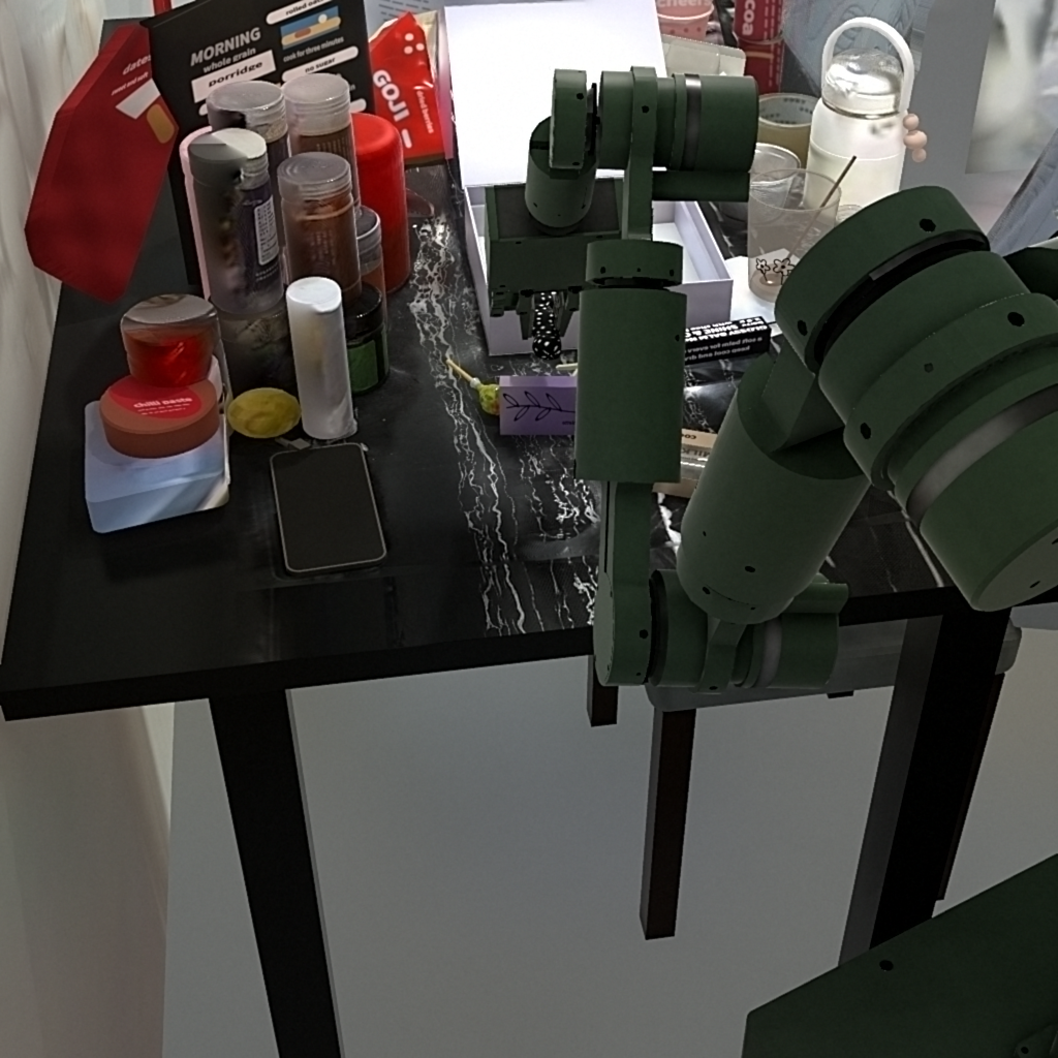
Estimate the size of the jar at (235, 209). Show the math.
Real size ~ 15.0 cm
Edges: (223, 129), (252, 312)
Size in the image = sqrt((252 - 223)**2 + (312 - 129)**2) = 185 px
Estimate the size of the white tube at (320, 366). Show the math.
Real size ~ 14.0 cm
Edges: (311, 277), (328, 439)
Size in the image = sqrt((328 - 311)**2 + (439 - 277)**2) = 163 px
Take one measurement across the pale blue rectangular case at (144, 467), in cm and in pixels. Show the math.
Real size ~ 11.4 cm
Edges: (84, 467), (229, 467)
Size in the image = 229 - 84 = 145 px
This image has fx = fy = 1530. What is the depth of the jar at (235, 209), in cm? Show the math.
Distance = focal length * real size / size in the image = 1530 * 15.0 / 185 = 124.1 cm
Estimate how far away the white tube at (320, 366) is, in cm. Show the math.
Distance = focal length * real size / size in the image = 1530 * 14.0 / 163 = 131.4 cm
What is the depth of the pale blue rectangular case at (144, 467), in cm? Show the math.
Distance = focal length * real size / size in the image = 1530 * 11.4 / 145 = 120.3 cm
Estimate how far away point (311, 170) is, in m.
1.265
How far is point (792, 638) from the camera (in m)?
0.879
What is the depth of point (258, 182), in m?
1.229
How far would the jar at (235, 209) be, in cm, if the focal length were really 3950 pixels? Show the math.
Distance = focal length * real size / size in the image = 3950 * 15.0 / 185 = 320.3 cm
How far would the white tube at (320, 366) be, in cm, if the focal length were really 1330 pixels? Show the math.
Distance = focal length * real size / size in the image = 1330 * 14.0 / 163 = 114.2 cm
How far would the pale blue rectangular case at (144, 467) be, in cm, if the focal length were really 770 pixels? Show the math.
Distance = focal length * real size / size in the image = 770 * 11.4 / 145 = 60.5 cm
